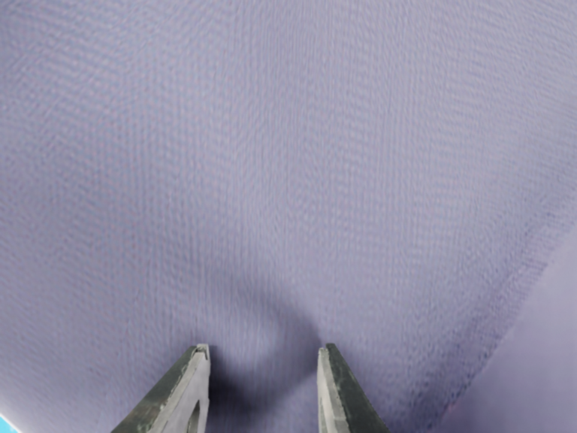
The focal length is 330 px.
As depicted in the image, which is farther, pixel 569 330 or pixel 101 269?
pixel 569 330

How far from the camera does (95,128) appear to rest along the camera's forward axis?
0.343 feet

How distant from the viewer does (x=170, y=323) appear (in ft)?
0.340

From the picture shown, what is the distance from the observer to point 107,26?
0.106 m

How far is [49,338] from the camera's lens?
0.109 m

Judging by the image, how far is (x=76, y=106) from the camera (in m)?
0.105

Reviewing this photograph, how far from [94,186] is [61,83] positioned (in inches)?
1.36

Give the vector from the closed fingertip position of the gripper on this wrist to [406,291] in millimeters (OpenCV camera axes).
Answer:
(47, -18, 12)

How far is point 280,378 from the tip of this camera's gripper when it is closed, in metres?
0.009

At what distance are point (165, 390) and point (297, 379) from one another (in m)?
0.043

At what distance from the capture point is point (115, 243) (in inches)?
4.11

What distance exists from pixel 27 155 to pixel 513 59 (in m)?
0.170

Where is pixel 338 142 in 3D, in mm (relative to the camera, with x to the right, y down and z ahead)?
(16, -24, 107)

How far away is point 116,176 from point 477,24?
0.132m

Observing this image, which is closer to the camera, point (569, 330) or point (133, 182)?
point (133, 182)

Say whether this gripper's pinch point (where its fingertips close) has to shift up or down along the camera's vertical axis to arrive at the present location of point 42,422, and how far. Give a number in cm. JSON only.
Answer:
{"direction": "down", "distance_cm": 2.7}

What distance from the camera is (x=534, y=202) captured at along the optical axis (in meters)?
0.126

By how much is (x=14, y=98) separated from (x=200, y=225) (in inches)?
2.82

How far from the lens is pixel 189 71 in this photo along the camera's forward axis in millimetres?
104

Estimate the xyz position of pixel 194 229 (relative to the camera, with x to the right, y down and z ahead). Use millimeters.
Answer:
(-29, 4, 103)

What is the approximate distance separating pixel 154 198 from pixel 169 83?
36mm

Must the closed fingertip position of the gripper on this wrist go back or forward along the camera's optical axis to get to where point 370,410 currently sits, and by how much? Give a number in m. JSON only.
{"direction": "back", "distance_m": 0.032}

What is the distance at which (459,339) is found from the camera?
0.117m

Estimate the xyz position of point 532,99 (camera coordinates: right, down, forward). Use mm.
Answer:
(91, -44, 125)
